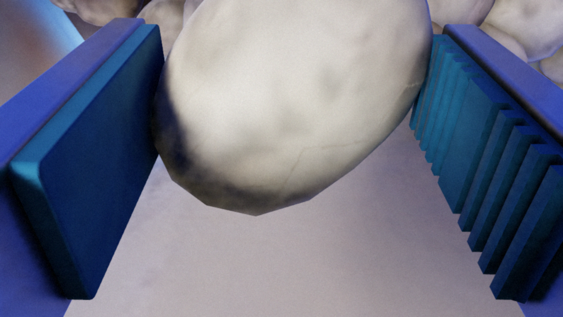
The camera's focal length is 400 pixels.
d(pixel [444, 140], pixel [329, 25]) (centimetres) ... 3
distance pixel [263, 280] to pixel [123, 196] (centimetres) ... 17
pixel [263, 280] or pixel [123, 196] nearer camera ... pixel [123, 196]
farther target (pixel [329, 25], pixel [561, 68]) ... pixel [561, 68]
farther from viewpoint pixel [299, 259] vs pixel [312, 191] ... pixel [299, 259]
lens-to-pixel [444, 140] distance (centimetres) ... 7
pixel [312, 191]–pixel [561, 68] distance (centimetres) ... 25
